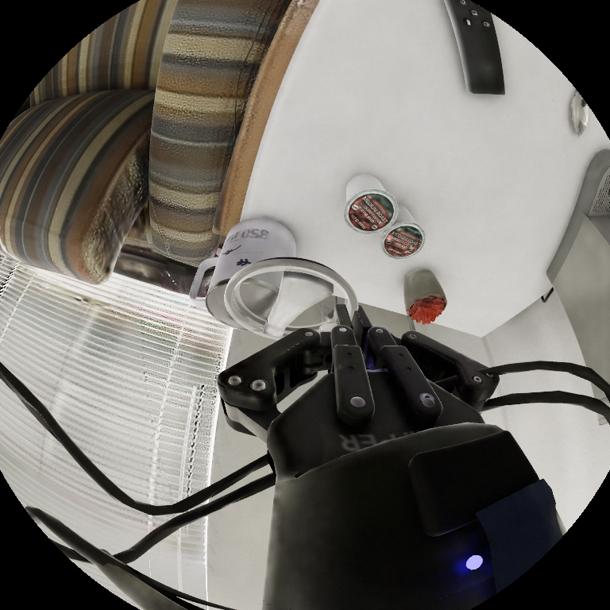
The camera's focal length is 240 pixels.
please estimate depth for the black remote control at x=469, y=89
Report lengths in cm. Format: JSON
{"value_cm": 10.8}
Which of the two, the point at x=482, y=116 or the point at x=202, y=129, is further from the camera? Format: JSON
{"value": "point at x=202, y=129"}
Report the depth value at the point at x=382, y=122. Report lengths in cm. Format: JSON
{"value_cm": 16.1}
Any idea how far the black remote control at x=469, y=89 is from the point at x=382, y=122? Report lengths in cm. Format: JSON
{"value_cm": 9.2}
Compare the depth of the point at x=107, y=162 and the point at x=498, y=237; which is closer to the camera? Format: JSON
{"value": "point at x=107, y=162"}
